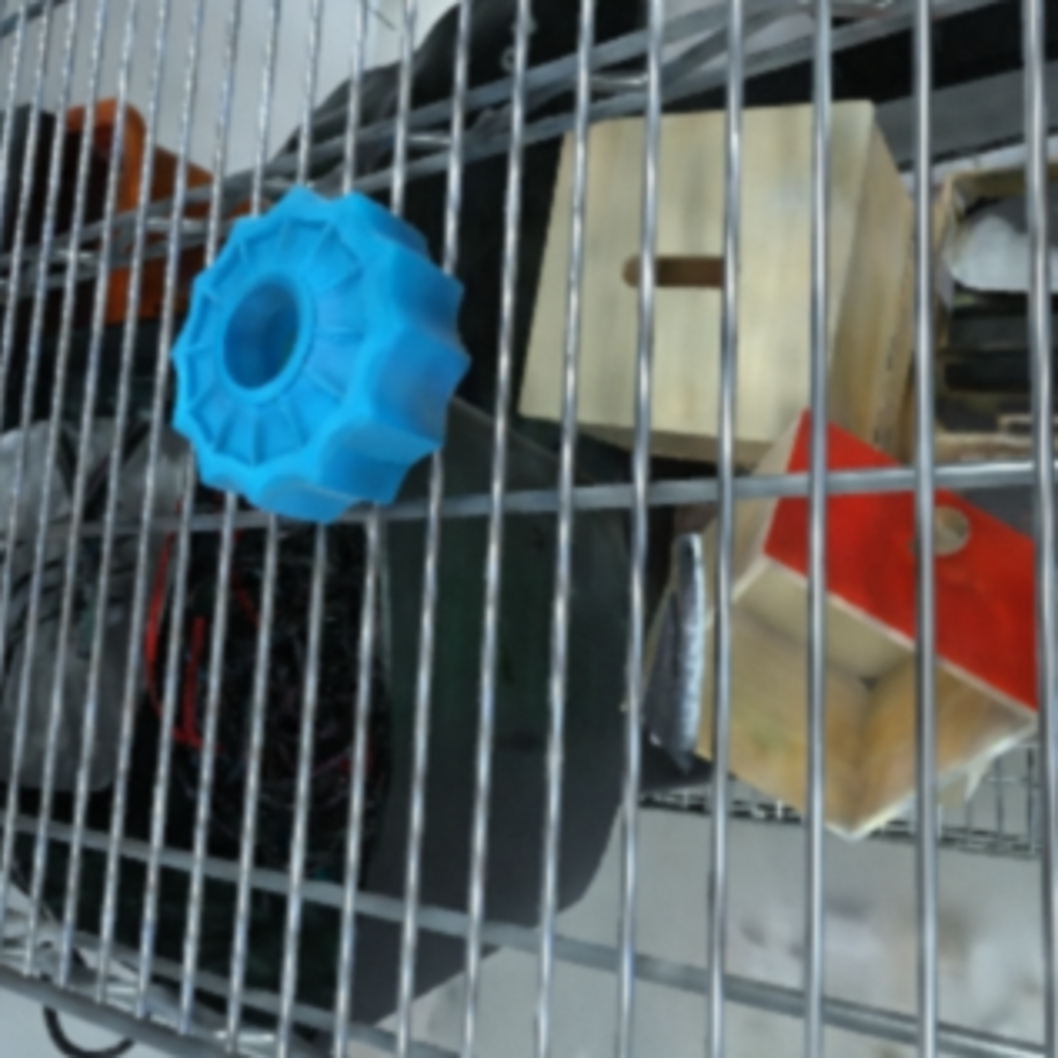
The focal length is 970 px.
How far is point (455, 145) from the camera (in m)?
0.264
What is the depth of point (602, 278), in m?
0.471
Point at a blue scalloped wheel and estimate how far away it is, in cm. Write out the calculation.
Pixel: (312, 335)
Opposite edges: (269, 510), (372, 201)
Size in pixels = sqrt((372 - 269)^2 + (510 - 201)^2) = 326 px
True size: about 8.0 cm
Depth = focal length * true size / size in pixels = 970 * 8.0 / 326 = 23.8 cm
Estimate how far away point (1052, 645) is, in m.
0.169
